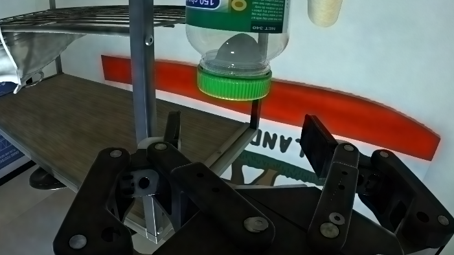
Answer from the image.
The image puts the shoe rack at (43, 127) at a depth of 48.9 cm.
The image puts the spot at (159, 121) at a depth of 51.8 cm.
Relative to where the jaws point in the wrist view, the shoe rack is 15.3 cm down.
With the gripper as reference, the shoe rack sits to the left.
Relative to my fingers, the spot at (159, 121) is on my left.
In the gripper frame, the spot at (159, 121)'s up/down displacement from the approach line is 15.6 cm down.
